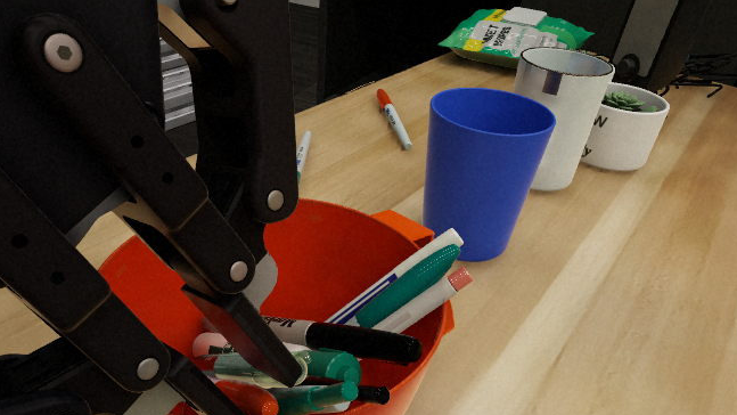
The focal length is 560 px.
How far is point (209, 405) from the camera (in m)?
0.136
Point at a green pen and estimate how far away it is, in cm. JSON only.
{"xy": [346, 391], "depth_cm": 14.2}
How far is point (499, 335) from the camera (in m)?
0.324
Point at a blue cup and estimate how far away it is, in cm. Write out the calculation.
Location: (485, 182)
Edge pixels: (426, 152), (528, 193)
Size in pixels = sqrt((528 - 426)**2 + (193 - 152)**2) = 110 px
True size ~ 6.9 cm
Depth = focal length * true size / size in pixels = 560 * 6.9 / 110 = 35.1 cm
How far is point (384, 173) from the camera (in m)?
0.473
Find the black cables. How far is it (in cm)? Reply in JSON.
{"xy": [697, 82], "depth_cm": 72.8}
